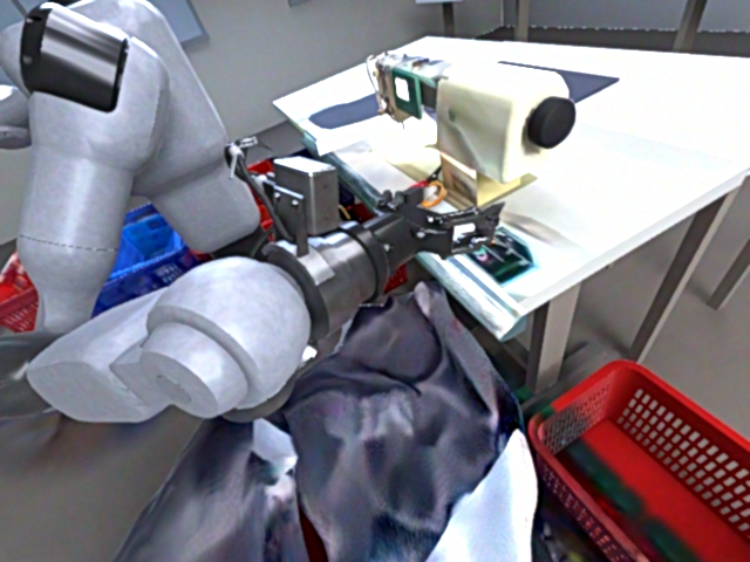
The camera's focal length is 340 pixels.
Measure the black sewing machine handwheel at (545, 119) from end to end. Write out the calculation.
Real span ≈ 7.1 cm
Opposite edges: (530, 114), (572, 128)
Apparent span = sqrt((572 - 530)^2 + (128 - 114)^2) = 44 px
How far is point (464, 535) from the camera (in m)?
0.411
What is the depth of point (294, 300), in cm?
21.3
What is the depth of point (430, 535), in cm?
42.3
